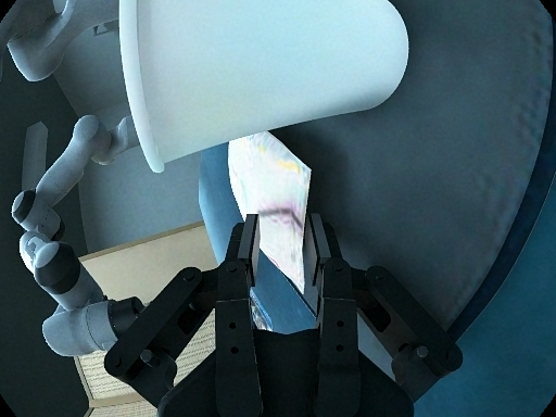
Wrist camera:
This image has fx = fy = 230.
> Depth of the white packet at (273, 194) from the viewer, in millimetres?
around 132 millimetres
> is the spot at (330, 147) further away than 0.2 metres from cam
no
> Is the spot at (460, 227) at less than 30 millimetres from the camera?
no
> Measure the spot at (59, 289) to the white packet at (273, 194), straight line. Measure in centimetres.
around 41.0 centimetres
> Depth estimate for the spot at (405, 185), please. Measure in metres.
around 0.083 metres
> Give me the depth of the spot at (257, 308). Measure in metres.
around 0.447 metres
